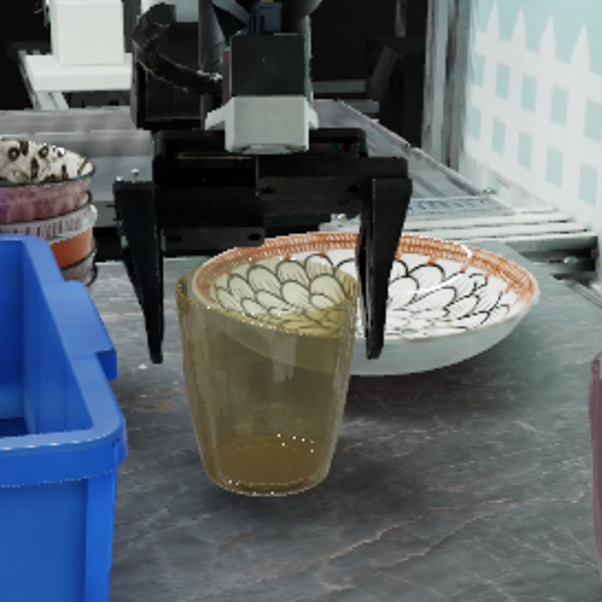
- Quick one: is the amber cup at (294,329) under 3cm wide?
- no
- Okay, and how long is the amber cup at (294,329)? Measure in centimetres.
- 11.5cm
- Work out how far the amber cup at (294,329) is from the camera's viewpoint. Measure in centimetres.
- 54.6cm
